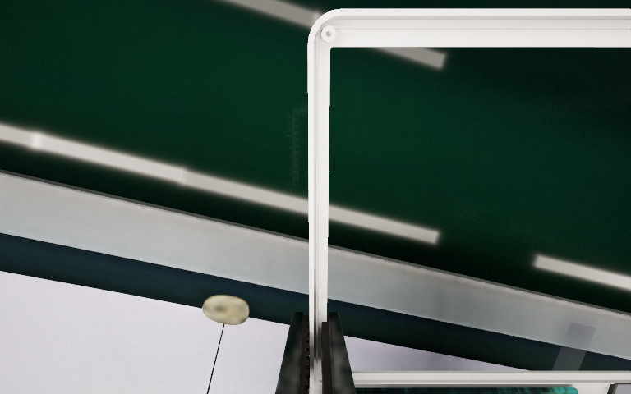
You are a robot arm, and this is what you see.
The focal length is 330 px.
Input: Which of point (101, 128) and the translucent grey strip @ (573, 354) is at the greater distance from the camera?
Output: the translucent grey strip @ (573, 354)
Input: I'd like the distance from the camera to point (449, 154).
Output: 260 mm
Input: Can you tell if point (204, 55) is more than 500 mm away from the camera? Write 1 for yes and 0 for no.
Output: 0
Input: Depth to point (110, 76), please.
Output: 226 mm
Input: What's the camera's distance to point (525, 96)?
Output: 258 mm
Input: What is the depth value of point (276, 103)?
Output: 240 mm
